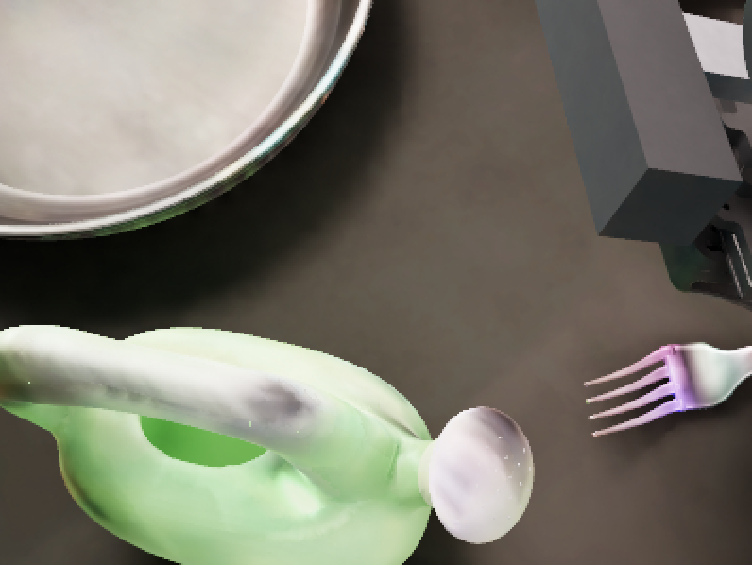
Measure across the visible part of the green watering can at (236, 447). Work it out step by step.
Physical size ≈ 14.3 cm
Edges: (57, 443), (530, 454)
Size in pixels = √((530 - 57)² + (454 - 443)²) = 473 px
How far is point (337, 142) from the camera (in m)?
0.497
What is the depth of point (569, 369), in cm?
46.0
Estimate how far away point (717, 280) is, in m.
0.345
